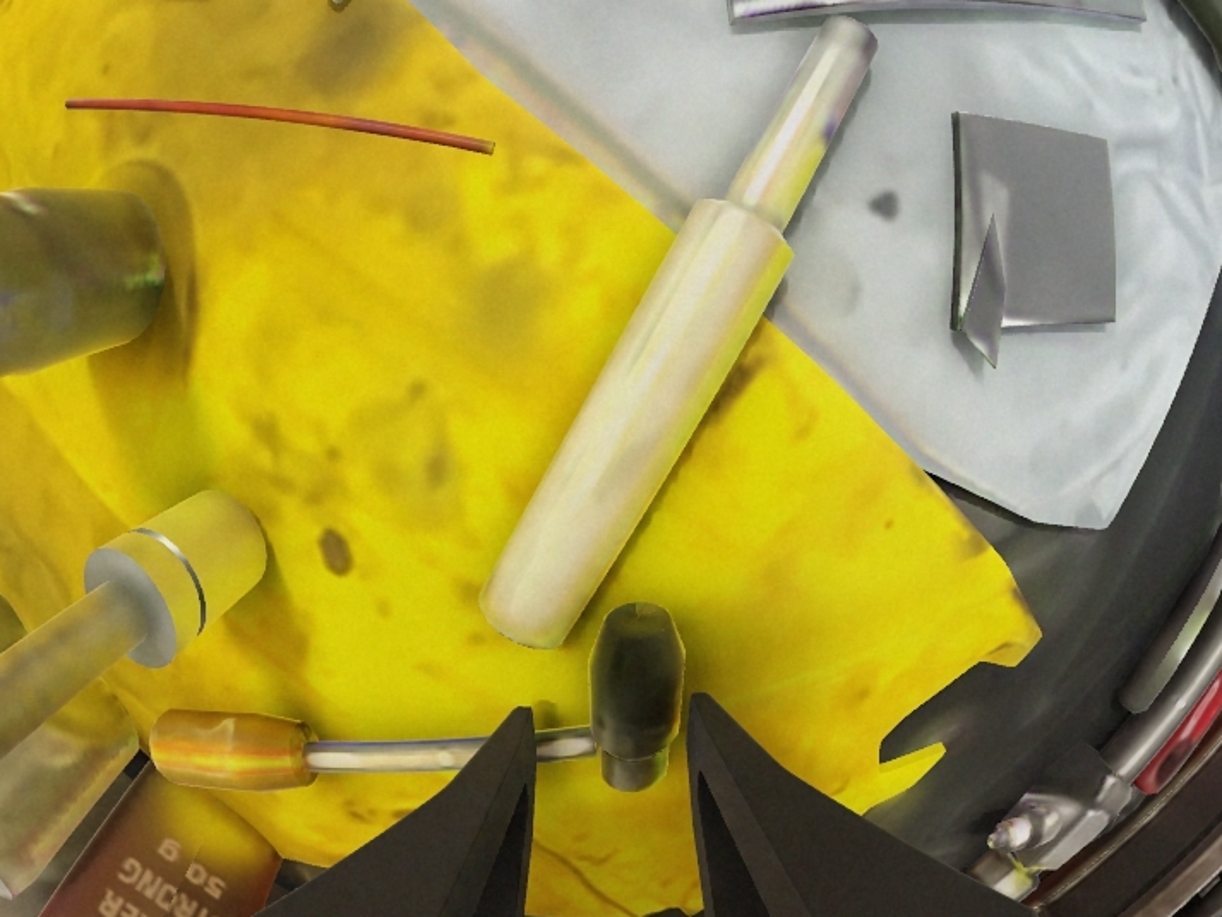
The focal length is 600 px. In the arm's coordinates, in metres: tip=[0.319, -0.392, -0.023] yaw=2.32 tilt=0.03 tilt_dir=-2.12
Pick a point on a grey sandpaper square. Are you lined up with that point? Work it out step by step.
Grey sandpaper square: pixel (1017, 225)
Where the gripper would land: (610, 684)
Error right in the image ~ 0.076 m
Error up in the image ~ 0.093 m
Image right, in the arm's axes = (cos(yaw), sin(yaw)) = (cos(2.32), sin(2.32)) = (-0.681, 0.732)
Image up, in the arm's axes = (-sin(yaw), cos(yaw)) = (-0.732, -0.681)
Move = error right * image right + error up * image up = 0.076 * (-0.681, 0.732) + 0.093 * (-0.732, -0.681) = (-0.120, -0.008) m
Target = tip + move = (0.319, -0.392) + (-0.120, -0.008) = (0.199, -0.400) m
Distance to move = sqrt((-0.120)**2 + (-0.008)**2) = 0.120 m
Lined up (within 0.02 m)? 0.120 >= 0.02, so no
